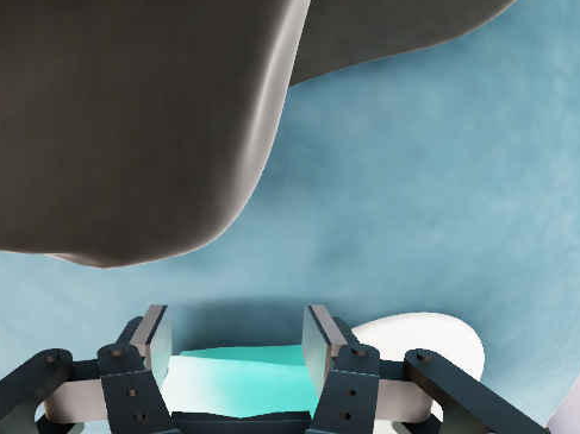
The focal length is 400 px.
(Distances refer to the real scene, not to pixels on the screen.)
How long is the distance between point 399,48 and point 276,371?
5.41 inches

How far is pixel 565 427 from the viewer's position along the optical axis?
1.351 ft

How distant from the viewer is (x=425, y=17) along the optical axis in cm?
12.3

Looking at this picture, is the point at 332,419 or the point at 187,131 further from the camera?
the point at 332,419

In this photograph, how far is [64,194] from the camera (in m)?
0.04

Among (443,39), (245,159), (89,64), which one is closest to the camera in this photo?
(89,64)

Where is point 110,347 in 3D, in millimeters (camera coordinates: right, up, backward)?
(-49, -36, -99)

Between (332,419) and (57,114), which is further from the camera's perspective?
(332,419)

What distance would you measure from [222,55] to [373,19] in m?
0.11

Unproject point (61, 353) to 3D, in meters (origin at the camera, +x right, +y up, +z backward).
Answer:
(-0.063, -0.038, -0.095)

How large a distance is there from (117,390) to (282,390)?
102 mm

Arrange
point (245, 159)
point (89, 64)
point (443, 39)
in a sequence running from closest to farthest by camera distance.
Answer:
point (89, 64) < point (245, 159) < point (443, 39)

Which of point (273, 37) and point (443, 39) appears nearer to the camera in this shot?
point (273, 37)

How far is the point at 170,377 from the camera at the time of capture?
0.17 metres

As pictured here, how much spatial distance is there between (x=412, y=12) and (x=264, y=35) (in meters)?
0.10

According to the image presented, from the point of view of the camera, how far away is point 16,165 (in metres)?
0.03

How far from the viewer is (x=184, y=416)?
7.8cm

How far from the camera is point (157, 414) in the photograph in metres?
0.07

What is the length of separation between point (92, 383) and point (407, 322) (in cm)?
16.1

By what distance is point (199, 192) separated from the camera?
0.05 m

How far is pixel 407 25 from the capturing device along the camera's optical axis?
0.13 m

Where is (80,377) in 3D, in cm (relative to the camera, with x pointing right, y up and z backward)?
(-5.6, -4.3, -9.2)
